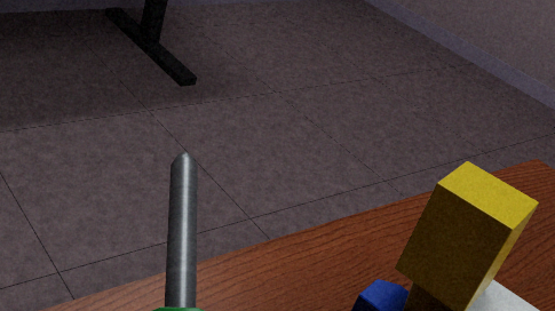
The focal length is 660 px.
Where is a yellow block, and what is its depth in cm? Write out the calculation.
Position in the image: (459, 228)
Endpoints: (415, 227), (495, 275)
Apparent span = √((495 − 415)² + (275 − 227)²) = 93 px
Physical span ≈ 1.9 cm
Distance = focal length × physical span / apparent span = 660 × 1.9 / 93 = 13.5 cm
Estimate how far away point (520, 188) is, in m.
0.919
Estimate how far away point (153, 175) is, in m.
2.011
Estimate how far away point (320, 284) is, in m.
0.664
